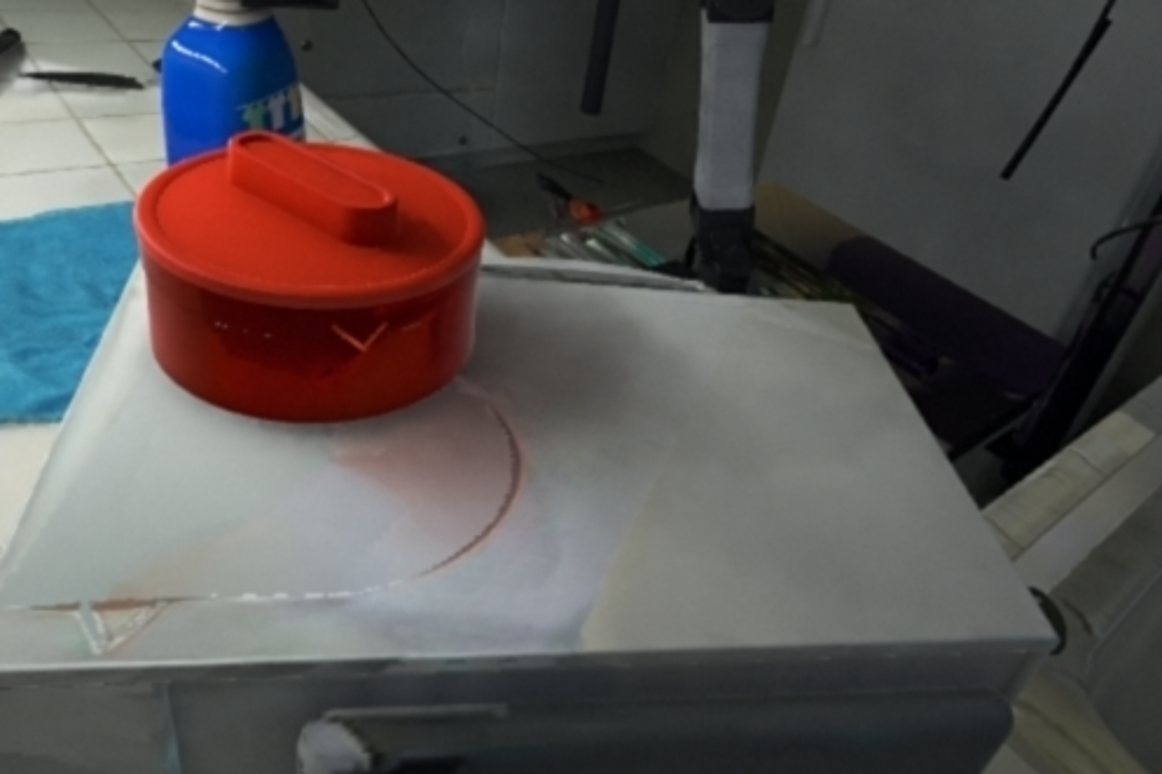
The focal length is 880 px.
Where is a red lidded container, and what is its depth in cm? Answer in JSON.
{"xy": [372, 251], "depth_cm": 31.7}
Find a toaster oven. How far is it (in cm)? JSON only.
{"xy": [739, 531], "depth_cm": 32.1}
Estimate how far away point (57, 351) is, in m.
0.599
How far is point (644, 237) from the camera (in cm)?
124.3
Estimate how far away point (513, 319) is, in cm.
40.2
